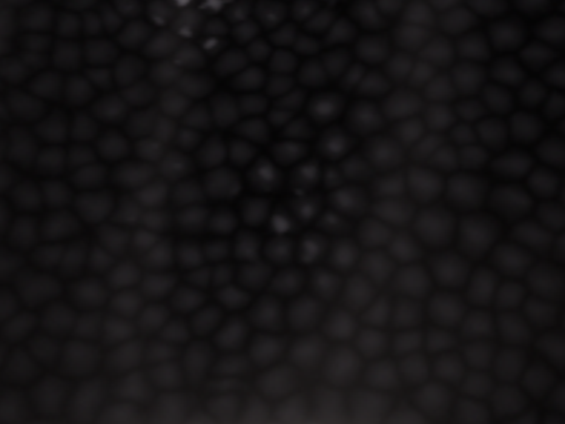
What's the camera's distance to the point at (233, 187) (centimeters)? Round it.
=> Around 8 centimeters.
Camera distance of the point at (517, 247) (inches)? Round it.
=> I'd say 3 inches.
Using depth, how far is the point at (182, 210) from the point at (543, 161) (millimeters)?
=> Roughly 26 millimeters in a straight line.
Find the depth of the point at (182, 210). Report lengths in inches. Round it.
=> Estimated at 3 inches.
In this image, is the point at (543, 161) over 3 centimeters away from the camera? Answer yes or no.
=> yes
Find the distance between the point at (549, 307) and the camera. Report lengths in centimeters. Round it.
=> It's 7 centimeters away.
